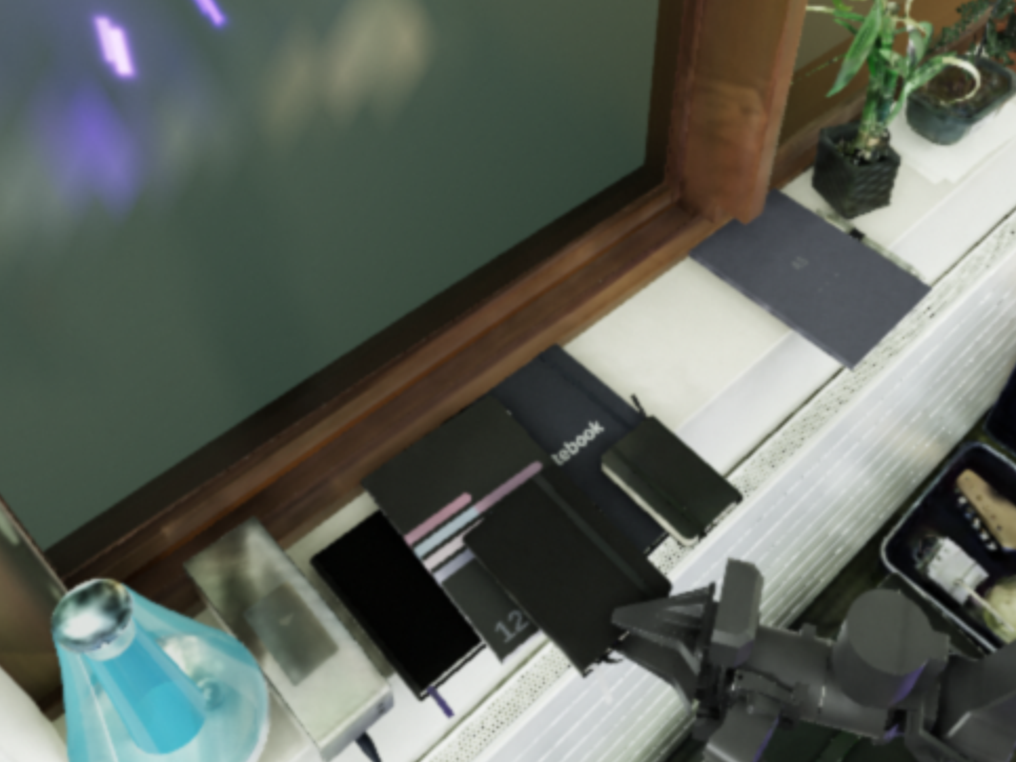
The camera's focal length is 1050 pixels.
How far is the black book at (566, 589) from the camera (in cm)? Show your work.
Actual size ≈ 9.5 cm
Edge pixels: (533, 622), (624, 536)
Size in the image = √((624 − 533)² + (622 − 536)²) = 125 px
Depth = focal length × actual size / size in the image = 1050 × 9.5 / 125 = 79.8 cm
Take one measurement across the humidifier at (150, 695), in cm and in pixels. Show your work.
Actual size ≈ 12.8 cm
Edge pixels: (65, 706), (264, 682)
Size in the image = √((264 − 65)² + (706 − 682)²) = 200 px
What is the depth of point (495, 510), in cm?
83.2
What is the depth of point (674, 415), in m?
0.961
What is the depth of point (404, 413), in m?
0.938
